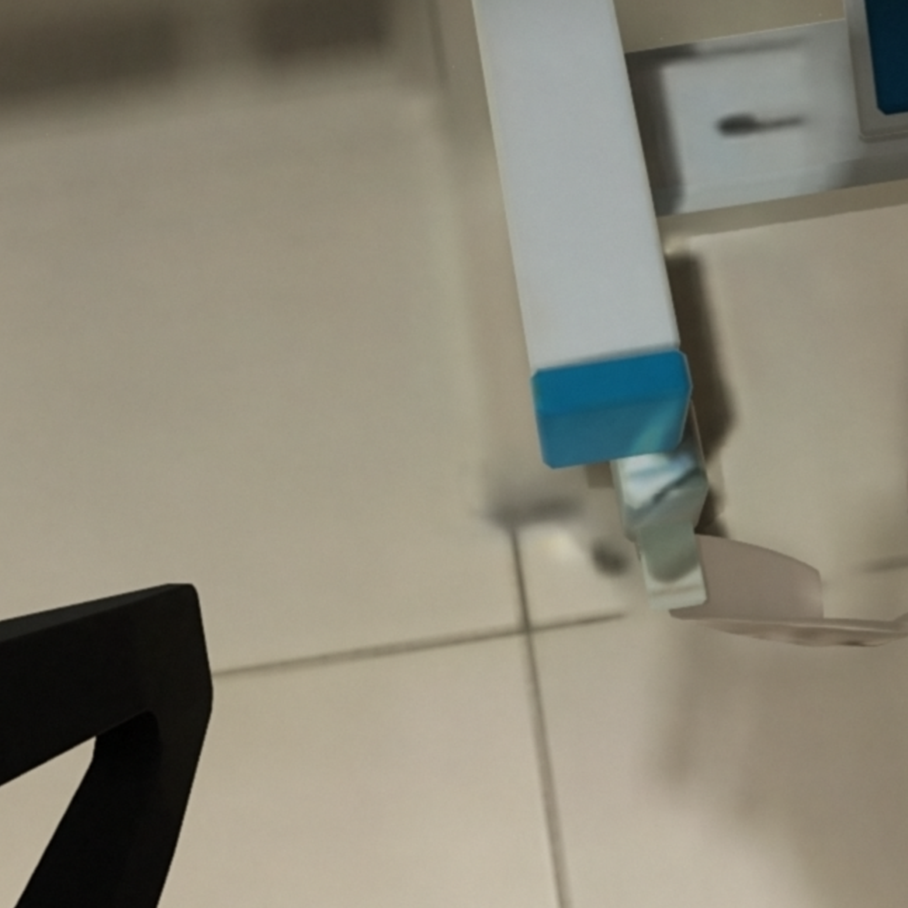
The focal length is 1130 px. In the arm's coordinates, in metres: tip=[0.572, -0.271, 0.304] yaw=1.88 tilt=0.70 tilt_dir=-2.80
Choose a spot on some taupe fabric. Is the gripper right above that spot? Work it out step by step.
Taupe fabric: at (759, 584)
Spot straight below the gripper: (618, 788)
Gap right in the image ~ 0.064 m
Gap up in the image ~ 0.090 m
Image right, in the arm's axes = (cos(yaw), sin(yaw)) = (cos(1.88), sin(1.88)) = (-0.304, 0.953)
Image up, in the arm's axes = (-sin(yaw), cos(yaw)) = (-0.953, -0.304)
Move = gap right * image right + gap up * image up = 0.064 * (-0.304, 0.953) + 0.090 * (-0.953, -0.304) = (-0.105, 0.034) m
Target = tip + move = (0.572, -0.271) + (-0.105, 0.034) = (0.467, -0.237) m
Length of the move = sqrt((-0.105)**2 + 0.034**2) = 0.110 m
Lined up (within 0.02 m)? 0.110 >= 0.02, so no
